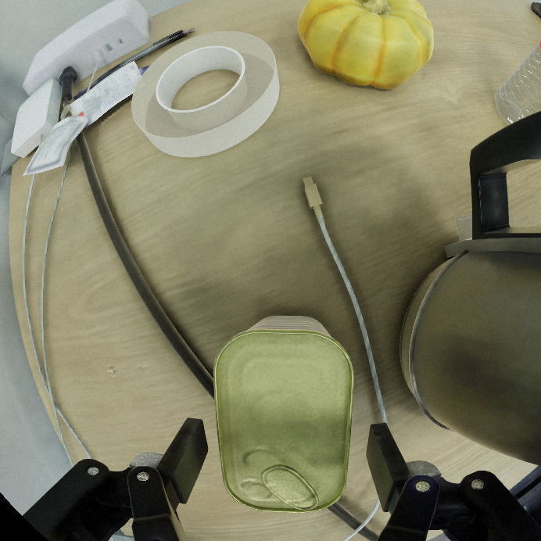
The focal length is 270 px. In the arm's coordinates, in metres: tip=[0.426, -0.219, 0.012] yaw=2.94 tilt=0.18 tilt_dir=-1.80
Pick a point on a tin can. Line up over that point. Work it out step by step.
Tin can: at (277, 324)
Where the gripper would land: (290, 383)
Offset right in the image ≈ -0.005 m
Offset up in the image ≈ 0.051 m
Image right, in the arm's axes = (cos(yaw), sin(yaw)) = (cos(2.94), sin(2.94)) = (-0.980, 0.200)
Image up, in the arm's axes = (-sin(yaw), cos(yaw)) = (-0.200, -0.980)
Move = offset right × image right + offset up × image up = -0.005 × (-0.980, 0.200) + 0.051 × (-0.200, -0.980) = (-0.005, -0.051) m
New position = tip + move = (0.426, -0.219) + (-0.005, -0.051) = (0.421, -0.270) m
Distance to move = √((-0.005)² + (-0.051)²) = 0.051 m
Lined up already (within 0.02 m)? 0.051 ≥ 0.02, so no
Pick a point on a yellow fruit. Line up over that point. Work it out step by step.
Yellow fruit: at (360, 36)
Where the gripper would land: (290, 383)
Offset right in the image ≈ 0.052 m
Offset up in the image ≈ 0.246 m
Image right, in the arm's axes = (cos(yaw), sin(yaw)) = (cos(2.94), sin(2.94)) = (-0.980, 0.200)
Image up, in the arm's axes = (-sin(yaw), cos(yaw)) = (-0.200, -0.980)
Move = offset right × image right + offset up × image up = 0.052 × (-0.980, 0.200) + 0.246 × (-0.200, -0.980) = (-0.100, -0.231) m
New position = tip + move = (0.426, -0.219) + (-0.100, -0.231) = (0.326, -0.450) m
Distance to move = √((-0.100)² + (-0.231)²) = 0.252 m
Lined up already (within 0.02 m)? 0.252 ≥ 0.02, so no
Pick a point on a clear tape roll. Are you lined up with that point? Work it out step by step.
Clear tape roll: at (217, 120)
Where the gripper would land: (290, 383)
Offset right in the image ≈ -0.053 m
Offset up in the image ≈ 0.185 m
Image right, in the arm's axes = (cos(yaw), sin(yaw)) = (cos(2.94), sin(2.94)) = (-0.980, 0.200)
Image up, in the arm's axes = (-sin(yaw), cos(yaw)) = (-0.200, -0.980)
Move = offset right × image right + offset up × image up = -0.053 × (-0.980, 0.200) + 0.185 × (-0.200, -0.980) = (0.015, -0.192) m
New position = tip + move = (0.426, -0.219) + (0.015, -0.192) = (0.441, -0.411) m
Distance to move = √(0.015² + (-0.192)²) = 0.193 m
Lined up (within 0.02 m)? 0.193 ≥ 0.02, so no
